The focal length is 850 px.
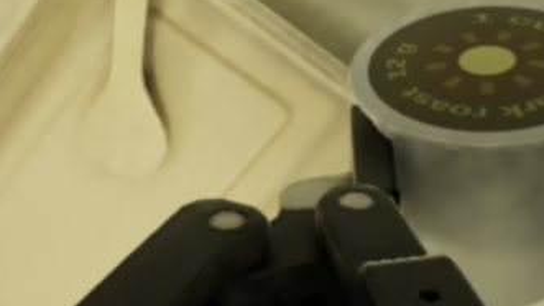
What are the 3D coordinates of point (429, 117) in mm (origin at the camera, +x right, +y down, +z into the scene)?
(26, -6, 141)

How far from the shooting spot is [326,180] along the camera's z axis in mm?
143

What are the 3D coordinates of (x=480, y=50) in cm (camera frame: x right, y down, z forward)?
(3.8, -1.9, 15.5)

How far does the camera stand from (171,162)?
355mm

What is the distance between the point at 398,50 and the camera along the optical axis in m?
0.160

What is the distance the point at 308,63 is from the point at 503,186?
17.6 centimetres

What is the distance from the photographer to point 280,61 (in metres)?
0.336

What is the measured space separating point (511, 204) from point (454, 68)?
0.026 metres

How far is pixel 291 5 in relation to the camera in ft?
1.083

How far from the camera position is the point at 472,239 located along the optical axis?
0.152 m

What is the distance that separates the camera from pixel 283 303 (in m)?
0.121

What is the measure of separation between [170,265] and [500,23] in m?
0.087

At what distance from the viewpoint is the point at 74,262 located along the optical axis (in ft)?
1.244

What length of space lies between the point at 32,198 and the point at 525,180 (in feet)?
0.871

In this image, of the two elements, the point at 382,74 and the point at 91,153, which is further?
the point at 91,153

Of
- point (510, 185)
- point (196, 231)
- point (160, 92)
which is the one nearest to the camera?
point (196, 231)
